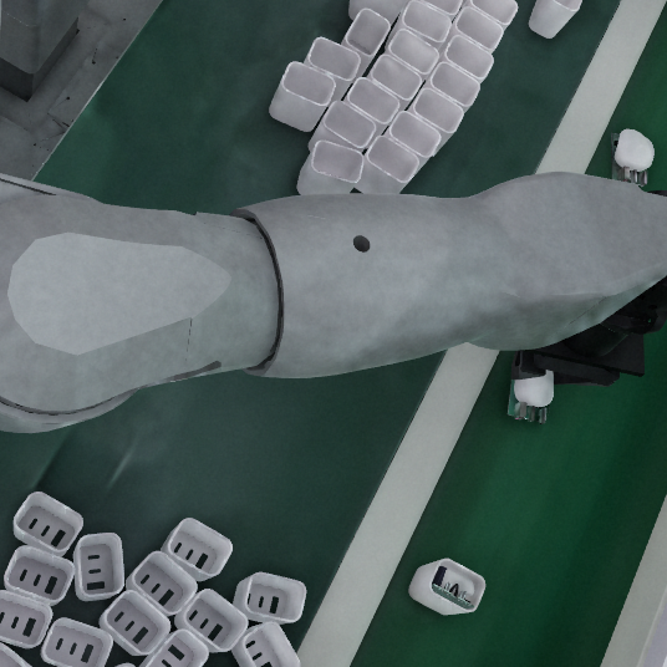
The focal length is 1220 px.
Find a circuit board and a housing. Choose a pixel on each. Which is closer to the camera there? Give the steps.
Circuit board: at (530, 407), depth: about 102.4 cm
Housing: at (162, 569), depth: about 89.9 cm
Compare the depths: 89.9 < 102.4
Answer: housing
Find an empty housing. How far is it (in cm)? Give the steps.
Pixel: (290, 102)
Edges: (278, 86), (325, 108)
Size in pixels = sqrt((325 - 278)^2 + (108 - 86)^2) = 52 px
Actual size: about 4.2 cm
Distance = focal length * actual size / size in pixels = 1220 * 4.2 / 52 = 98.5 cm
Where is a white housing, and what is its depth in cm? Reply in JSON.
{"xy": [449, 596], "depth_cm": 92.7}
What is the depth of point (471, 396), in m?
1.028
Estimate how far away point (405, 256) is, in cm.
68.4
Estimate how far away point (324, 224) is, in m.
0.668
